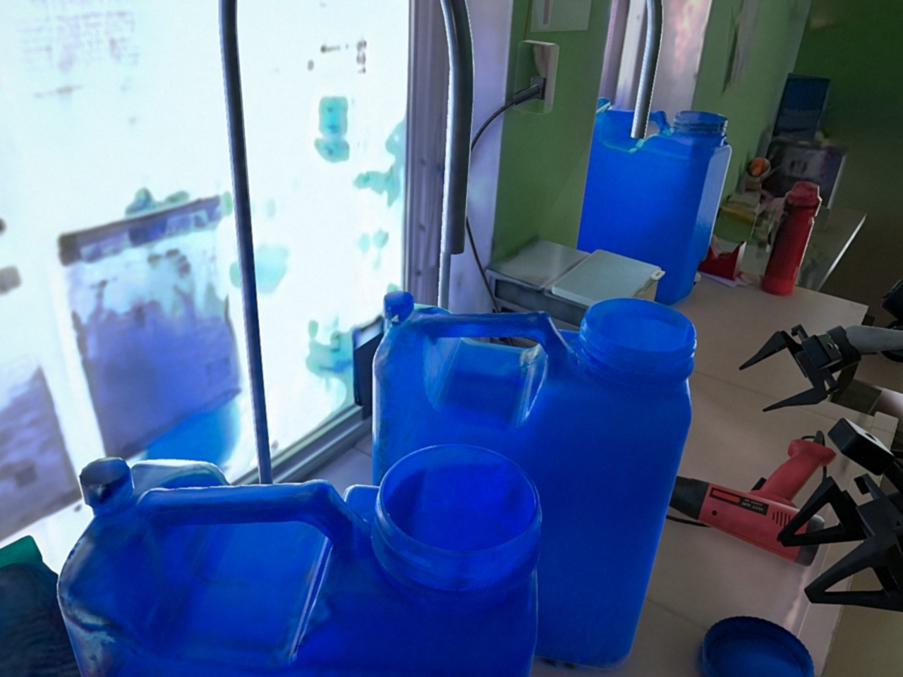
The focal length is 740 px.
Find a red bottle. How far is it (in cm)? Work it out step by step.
Location: (798, 209)
Opposite edges: (769, 291), (804, 181)
Apparent size = sqrt((804 - 769)**2 + (291 - 181)**2) = 115 px
Physical size ~ 27.1 cm
Distance from the camera = focal length * physical size / apparent size = 740 * 27.1 / 115 = 174.4 cm
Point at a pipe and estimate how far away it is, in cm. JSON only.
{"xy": [255, 348], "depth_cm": 63.0}
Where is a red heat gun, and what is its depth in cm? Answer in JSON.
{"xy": [697, 500], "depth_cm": 104.6}
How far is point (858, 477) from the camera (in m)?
0.709
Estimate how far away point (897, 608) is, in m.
0.622
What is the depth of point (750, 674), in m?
0.851
